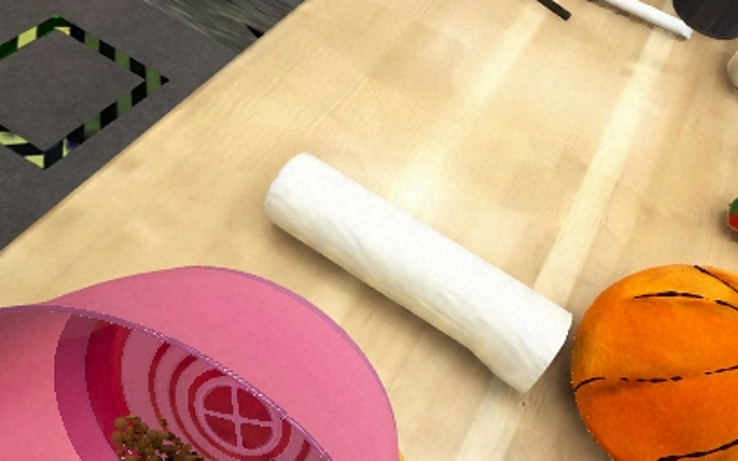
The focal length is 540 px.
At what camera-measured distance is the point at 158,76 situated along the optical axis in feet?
5.897

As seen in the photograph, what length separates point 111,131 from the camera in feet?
5.405

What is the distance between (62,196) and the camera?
150.0 centimetres

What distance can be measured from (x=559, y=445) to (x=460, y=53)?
0.360 m

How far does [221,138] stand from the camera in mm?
421

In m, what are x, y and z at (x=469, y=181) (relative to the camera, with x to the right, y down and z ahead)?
(0.082, -0.039, 0.433)

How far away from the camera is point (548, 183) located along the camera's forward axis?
1.459 feet

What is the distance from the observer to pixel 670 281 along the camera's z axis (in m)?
0.294

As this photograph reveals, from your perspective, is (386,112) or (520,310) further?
(386,112)

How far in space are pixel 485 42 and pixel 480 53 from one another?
1.9 cm

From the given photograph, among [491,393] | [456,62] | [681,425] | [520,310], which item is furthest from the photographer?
[456,62]

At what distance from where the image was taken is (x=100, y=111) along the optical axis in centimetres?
168.4

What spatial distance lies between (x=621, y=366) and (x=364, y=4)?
1.355ft

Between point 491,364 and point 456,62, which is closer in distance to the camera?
point 491,364

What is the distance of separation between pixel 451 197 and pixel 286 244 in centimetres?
13.4

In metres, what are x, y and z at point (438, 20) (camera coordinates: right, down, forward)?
(0.070, -0.207, 0.540)

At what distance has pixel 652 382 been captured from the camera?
0.878 feet
